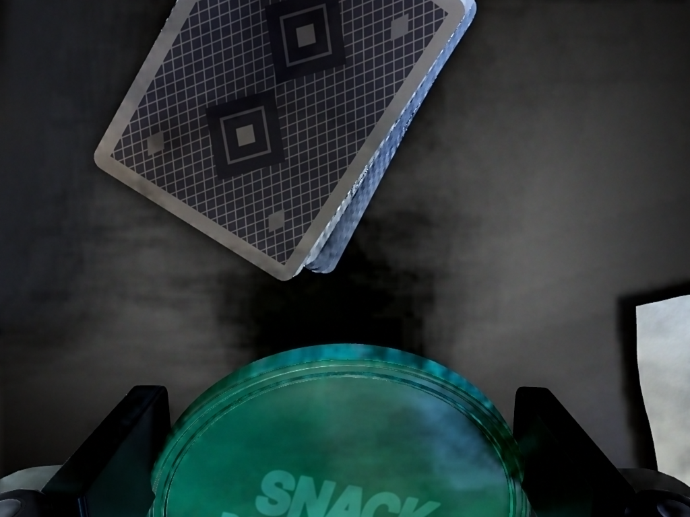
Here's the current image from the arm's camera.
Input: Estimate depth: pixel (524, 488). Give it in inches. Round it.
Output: 4 inches from the camera.
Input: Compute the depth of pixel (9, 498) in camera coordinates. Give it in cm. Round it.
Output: It's roughly 7 centimeters from the lens.
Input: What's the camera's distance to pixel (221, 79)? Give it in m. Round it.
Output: 0.13 meters from the camera.
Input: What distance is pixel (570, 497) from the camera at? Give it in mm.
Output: About 86 millimeters.
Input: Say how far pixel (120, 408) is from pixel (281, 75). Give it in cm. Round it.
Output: Around 9 centimeters.
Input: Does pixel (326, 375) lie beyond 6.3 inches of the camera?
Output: no
